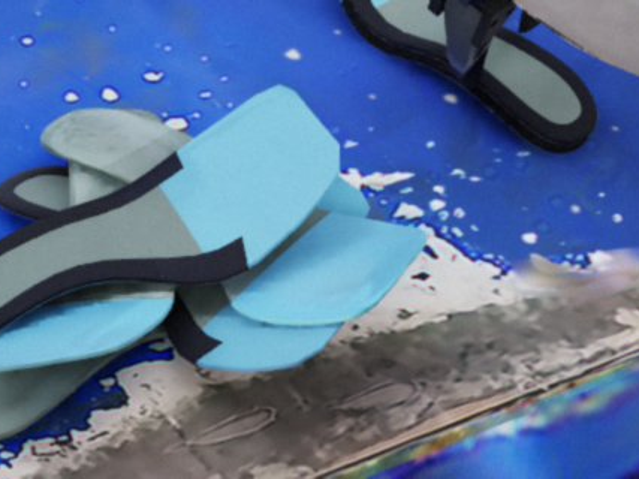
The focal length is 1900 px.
[request] If you stretched a string from the insole @ (255, 165) straight to the spot at pixel (512, 261), how long would it be?
(A) 47 mm
(B) 178 mm
(C) 91 mm
[reply] B
[request] How far away does the insole @ (255, 165) sit from the point where this was shot?
(A) 1775 mm
(B) 941 mm
(C) 498 mm
(D) 264 mm
[reply] B
[request] Guess how far the spot at pixel (512, 261) is from the lens.
(A) 487 mm
(B) 1043 mm
[reply] B
[request] Looking at this photo, what's the depth of the spot at pixel (301, 168)?
(A) 927 mm
(B) 550 mm
(C) 327 mm
(D) 194 mm
[reply] A
[request] Which is the more distant of the spot at pixel (301, 255) and the spot at pixel (401, 136)?
(A) the spot at pixel (301, 255)
(B) the spot at pixel (401, 136)
[reply] B
[request] what is distance of the spot at pixel (151, 228) to the camera
(A) 1947 mm
(B) 464 mm
(C) 950 mm
[reply] C
